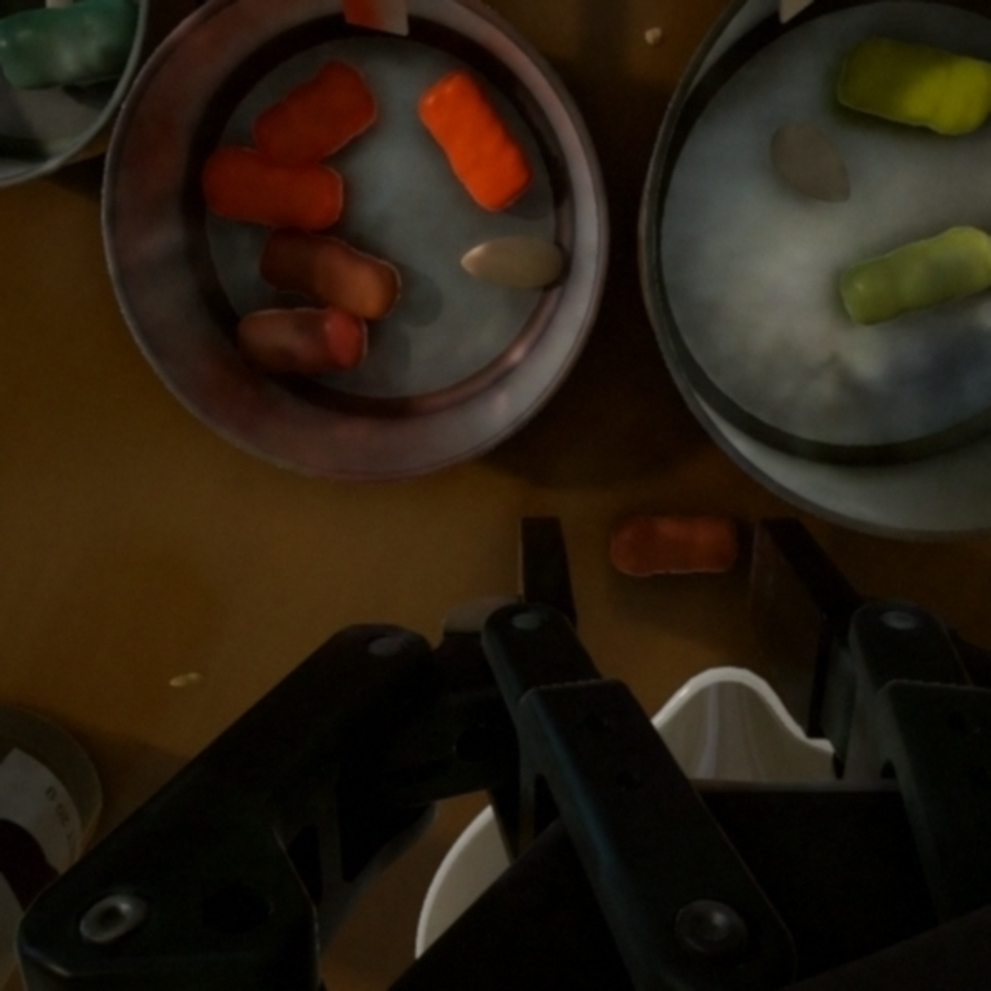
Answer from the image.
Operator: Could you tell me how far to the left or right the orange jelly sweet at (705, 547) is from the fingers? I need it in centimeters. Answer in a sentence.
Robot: Relative to the jaws, the side-to-side position of the orange jelly sweet at (705, 547) is 1.1 centimeters right.
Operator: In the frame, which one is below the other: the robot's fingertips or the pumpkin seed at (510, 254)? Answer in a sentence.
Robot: The robot's fingertips appear below the pumpkin seed at (510, 254) in the frame.
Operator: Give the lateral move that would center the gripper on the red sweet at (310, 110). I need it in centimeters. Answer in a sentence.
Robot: The left/right displacement of the red sweet at (310, 110) relative to the tool tip is 5.8 centimeters left.
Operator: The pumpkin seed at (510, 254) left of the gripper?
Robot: Yes
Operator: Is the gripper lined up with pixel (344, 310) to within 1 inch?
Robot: No
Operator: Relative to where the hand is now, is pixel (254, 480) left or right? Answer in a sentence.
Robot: Aligning the TCP with pixel (254, 480) requires a shift to the left.
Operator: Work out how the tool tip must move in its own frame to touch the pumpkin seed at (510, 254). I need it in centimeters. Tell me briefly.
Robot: Shift 2.6 centimeters left, 5.4 centimeters up and 1.2 centimeters forward.
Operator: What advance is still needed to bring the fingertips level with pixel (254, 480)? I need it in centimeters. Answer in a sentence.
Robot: Projected onto the approach axis, the distance from the fingertips to pixel (254, 480) comes to 1.5 centimeters.
